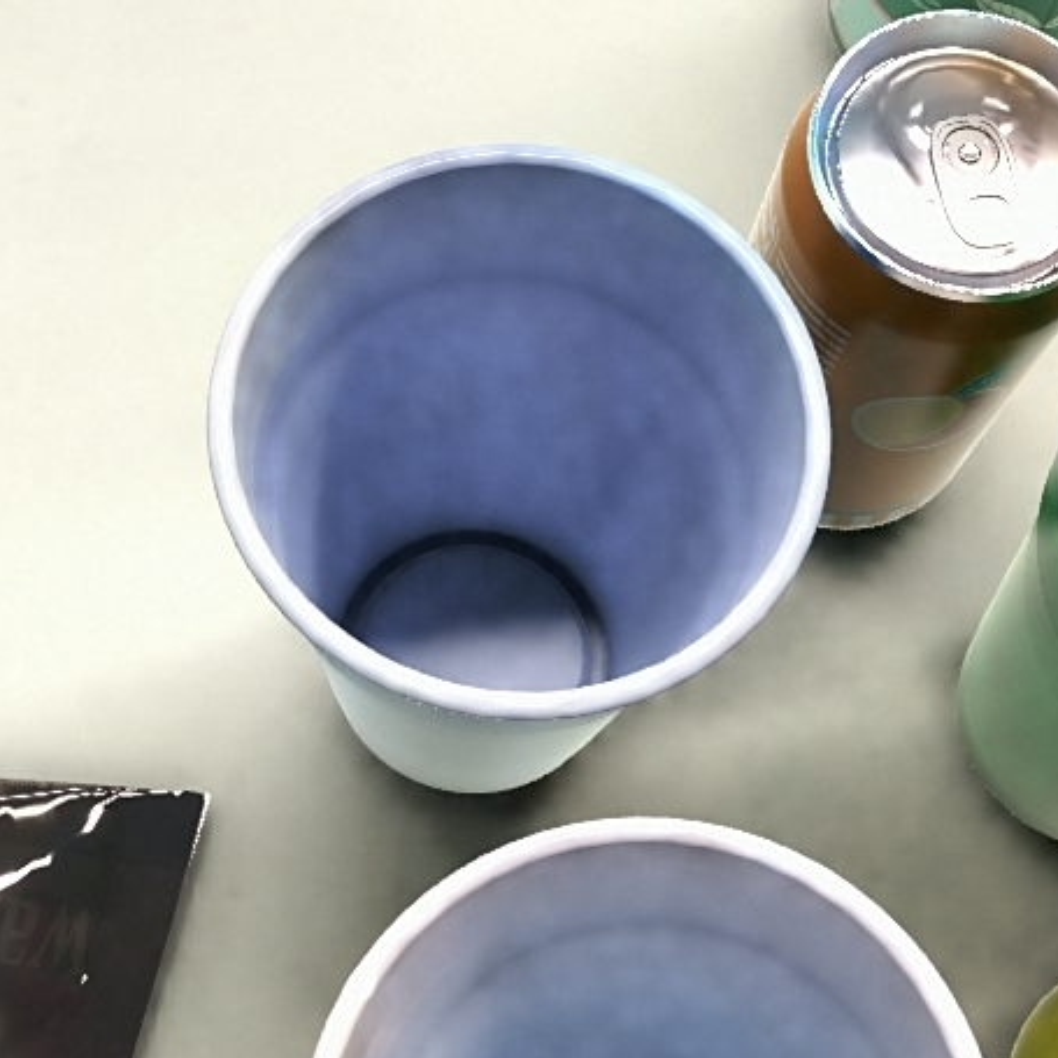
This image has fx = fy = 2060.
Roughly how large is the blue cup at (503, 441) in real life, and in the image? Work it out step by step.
True size ≈ 9.2 cm
Opposite edges: (268, 597), (767, 267)
Apparent size = sqrt((767 - 268)^2 + (597 - 267)^2) = 598 px
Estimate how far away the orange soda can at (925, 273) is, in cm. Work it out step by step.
True size ≈ 5.6 cm
Opposite edges: (776, 164), (1039, 357)
Apparent size = sqrt((1039 - 776)^2 + (357 - 164)^2) = 326 px
Depth = focal length * true size / apparent size = 2060 * 5.6 / 326 = 35.4 cm
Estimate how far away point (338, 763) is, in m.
0.411
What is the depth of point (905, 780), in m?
0.416
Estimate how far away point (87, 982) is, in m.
0.389
